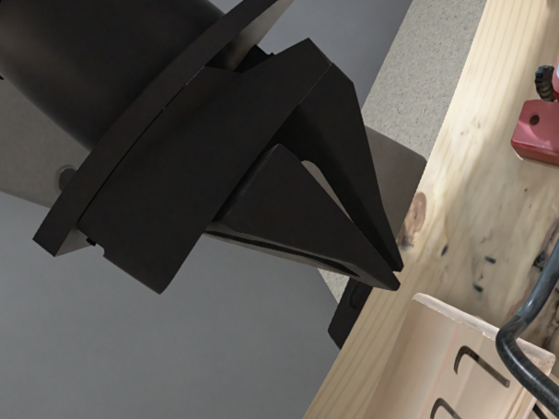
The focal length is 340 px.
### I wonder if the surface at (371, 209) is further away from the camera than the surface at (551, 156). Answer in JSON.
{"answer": false}

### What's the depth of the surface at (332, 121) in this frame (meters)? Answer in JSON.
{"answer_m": 0.083}

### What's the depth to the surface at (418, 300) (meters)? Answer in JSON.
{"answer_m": 0.241}

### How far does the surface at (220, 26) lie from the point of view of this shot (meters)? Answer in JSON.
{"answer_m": 0.070}

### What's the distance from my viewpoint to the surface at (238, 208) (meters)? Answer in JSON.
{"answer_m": 0.067}

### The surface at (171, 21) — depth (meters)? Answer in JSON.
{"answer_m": 0.069}

